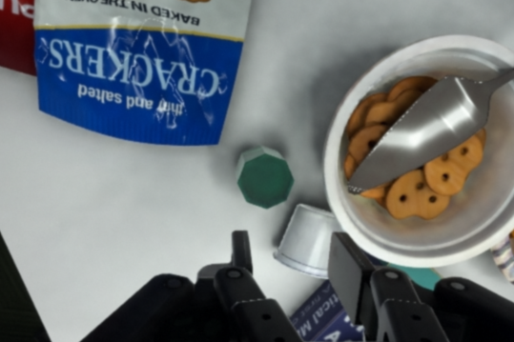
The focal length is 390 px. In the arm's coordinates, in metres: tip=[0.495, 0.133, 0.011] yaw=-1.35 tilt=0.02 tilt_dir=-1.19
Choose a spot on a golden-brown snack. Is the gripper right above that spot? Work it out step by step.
Golden-brown snack: at (465, 163)
Spot straight below the gripper: (260, 184)
Offset right in the picture ≈ 0.152 m
Offset up in the picture ≈ 0.017 m
Picture right, in the arm's axes = (cos(yaw), sin(yaw)) = (cos(-1.35), sin(-1.35)) = (0.219, -0.976)
Picture up, in the arm's axes = (-sin(yaw), cos(yaw)) = (0.976, 0.219)
Move = offset right · picture right + offset up · picture up = 0.152 · (0.219, -0.976) + 0.017 · (0.976, 0.219) = (0.050, -0.145) m
New position = tip + move = (0.495, 0.133) + (0.050, -0.145) = (0.545, -0.012) m
Distance to move = √(0.050² + (-0.145)²) = 0.153 m
Lined up (within 0.02 m)? 0.153 ≥ 0.02, so no
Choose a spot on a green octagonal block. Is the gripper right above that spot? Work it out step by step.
Green octagonal block: at (266, 172)
Spot straight below the gripper: (260, 184)
Offset right in the picture ≈ 0.004 m
Offset up in the picture ≈ 0.008 m
Picture right, in the arm's axes = (cos(yaw), sin(yaw)) = (cos(-1.35), sin(-1.35)) = (0.219, -0.976)
Picture up, in the arm's axes = (-sin(yaw), cos(yaw)) = (0.976, 0.219)
Move = offset right · picture right + offset up · picture up = 0.004 · (0.219, -0.976) + 0.008 · (0.976, 0.219) = (0.009, -0.002) m
New position = tip + move = (0.495, 0.133) + (0.009, -0.002) = (0.504, 0.131) m
Distance to move = √(0.009² + (-0.002)²) = 0.009 m
Lined up (within 0.02 m)? 0.009 < 0.02, so yes
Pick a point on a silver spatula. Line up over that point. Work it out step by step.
Silver spatula: at (442, 132)
Spot straight below the gripper: (260, 184)
Offset right in the picture ≈ 0.125 m
Offset up in the picture ≈ 0.041 m
Picture right, in the arm's axes = (cos(yaw), sin(yaw)) = (cos(-1.35), sin(-1.35)) = (0.219, -0.976)
Picture up, in the arm's axes = (-sin(yaw), cos(yaw)) = (0.976, 0.219)
Move = offset right · picture right + offset up · picture up = 0.125 · (0.219, -0.976) + 0.041 · (0.976, 0.219) = (0.067, -0.113) m
New position = tip + move = (0.495, 0.133) + (0.067, -0.113) = (0.562, 0.020) m
Distance to move = √(0.067² + (-0.113)²) = 0.131 m
Lined up already (within 0.02 m)? 0.131 ≥ 0.02, so no
